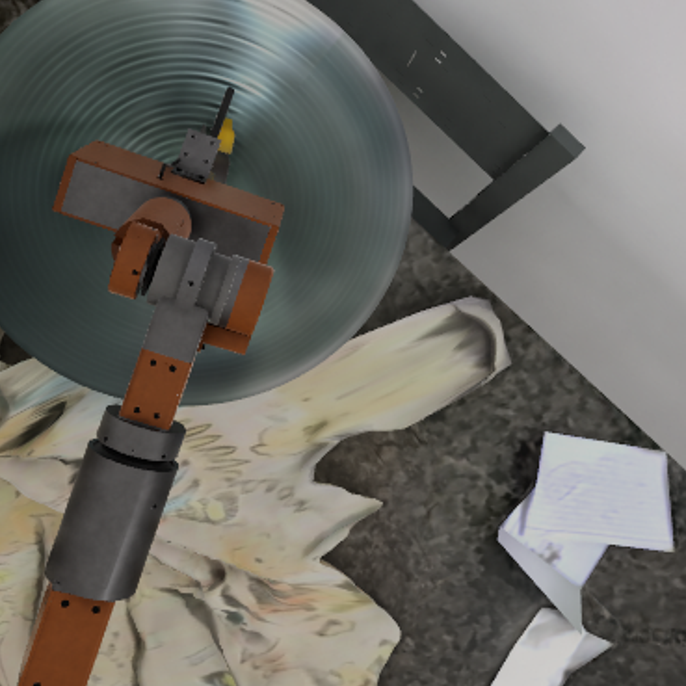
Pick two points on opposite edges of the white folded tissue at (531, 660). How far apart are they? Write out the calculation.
Real size ≈ 6.8 cm
Edges: (513, 647), (564, 683)
Size in the image = √((564 − 513)² + (683 − 647)²) = 62 px
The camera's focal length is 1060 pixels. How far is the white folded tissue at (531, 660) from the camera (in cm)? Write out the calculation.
Distance = focal length × real size ÷ size in the image = 1060 × 6.8 ÷ 62 = 116.3 cm
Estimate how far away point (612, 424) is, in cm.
117.2
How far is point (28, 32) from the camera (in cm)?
90.1
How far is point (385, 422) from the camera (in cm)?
105.2
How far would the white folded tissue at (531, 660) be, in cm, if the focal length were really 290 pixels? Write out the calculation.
Distance = focal length × real size ÷ size in the image = 290 × 6.8 ÷ 62 = 31.8 cm
